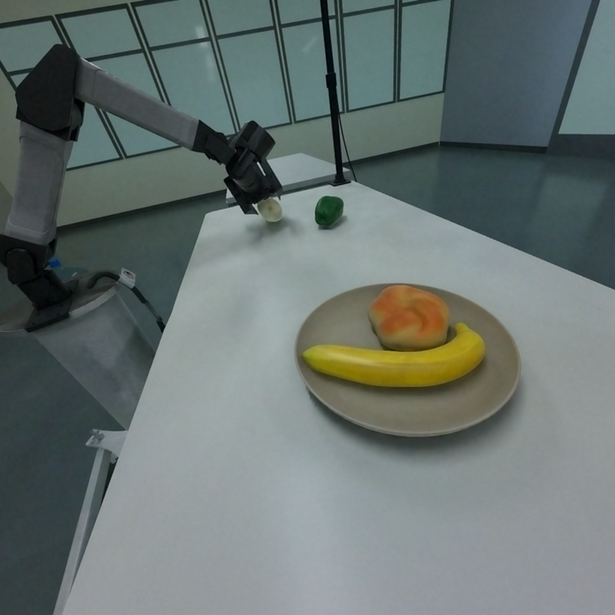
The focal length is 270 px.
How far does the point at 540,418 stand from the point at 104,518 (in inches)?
14.88

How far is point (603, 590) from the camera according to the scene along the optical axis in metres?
0.151

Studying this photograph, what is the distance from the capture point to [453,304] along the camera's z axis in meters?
0.339

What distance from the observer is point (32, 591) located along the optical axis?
2.603ft

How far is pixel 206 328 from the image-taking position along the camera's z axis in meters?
0.420

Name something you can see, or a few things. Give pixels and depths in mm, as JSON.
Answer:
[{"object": "yellow banana", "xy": [340, 360], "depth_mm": 267}, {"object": "white pear", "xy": [268, 206], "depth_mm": 760}, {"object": "green bell pepper", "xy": [327, 217], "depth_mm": 662}, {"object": "orange bread roll", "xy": [394, 316], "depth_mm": 301}]

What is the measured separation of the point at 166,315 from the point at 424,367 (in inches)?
80.27

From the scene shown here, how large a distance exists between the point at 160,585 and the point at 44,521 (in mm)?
1254

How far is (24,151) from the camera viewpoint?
0.442 m

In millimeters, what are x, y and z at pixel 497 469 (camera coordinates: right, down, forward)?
(145, 124, 206)

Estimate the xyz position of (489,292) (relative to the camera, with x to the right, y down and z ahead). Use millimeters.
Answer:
(254, -21, 377)

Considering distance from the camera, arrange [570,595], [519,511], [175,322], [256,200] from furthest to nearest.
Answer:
[256,200] > [175,322] > [519,511] > [570,595]

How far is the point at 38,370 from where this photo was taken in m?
1.664

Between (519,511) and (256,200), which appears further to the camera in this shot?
(256,200)

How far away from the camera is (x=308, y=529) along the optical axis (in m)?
0.195

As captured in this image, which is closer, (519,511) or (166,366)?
(519,511)

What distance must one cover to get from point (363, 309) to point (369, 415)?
166 mm

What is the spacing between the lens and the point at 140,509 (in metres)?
0.225
